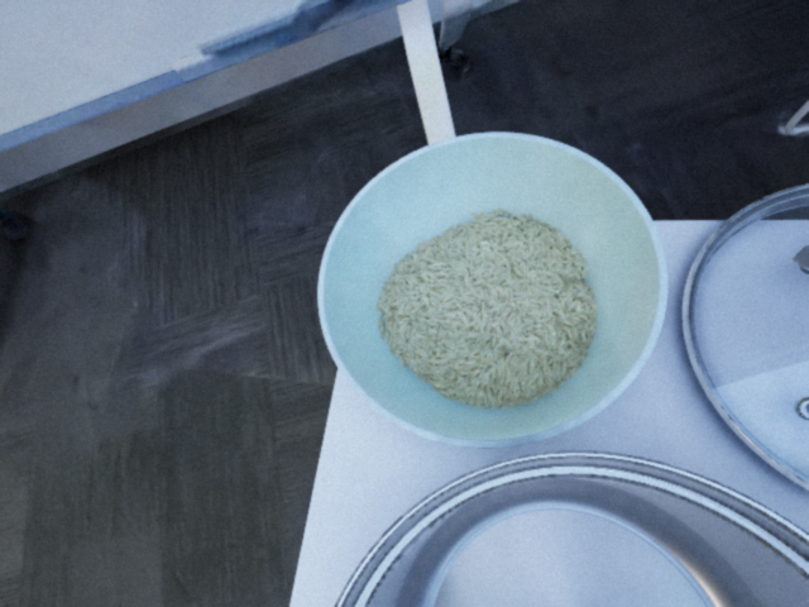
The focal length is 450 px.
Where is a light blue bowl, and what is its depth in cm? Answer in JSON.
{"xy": [517, 175], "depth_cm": 23.7}
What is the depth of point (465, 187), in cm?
25.0
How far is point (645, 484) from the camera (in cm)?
14.3
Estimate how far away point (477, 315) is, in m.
0.242
